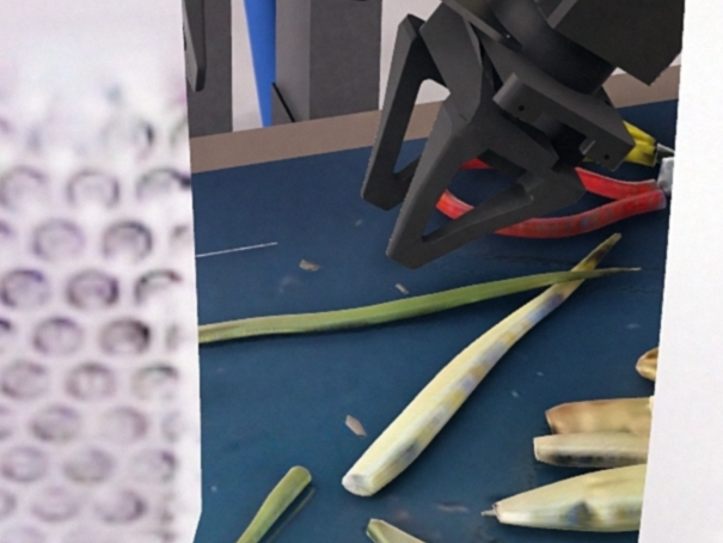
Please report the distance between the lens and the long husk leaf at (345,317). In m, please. 1.043 m.
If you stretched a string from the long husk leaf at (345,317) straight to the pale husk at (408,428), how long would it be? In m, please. 0.084 m.
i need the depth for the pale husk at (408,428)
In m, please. 0.974 m.
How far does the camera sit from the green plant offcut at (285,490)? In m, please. 0.954 m.
